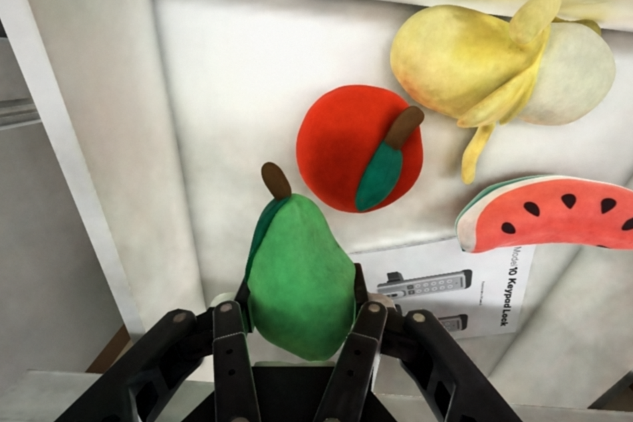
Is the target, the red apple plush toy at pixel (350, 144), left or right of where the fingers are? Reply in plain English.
My answer: right.
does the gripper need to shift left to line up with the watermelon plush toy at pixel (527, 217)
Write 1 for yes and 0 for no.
0
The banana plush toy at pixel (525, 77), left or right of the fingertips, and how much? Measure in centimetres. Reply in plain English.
Probably 11.3 cm to the right.
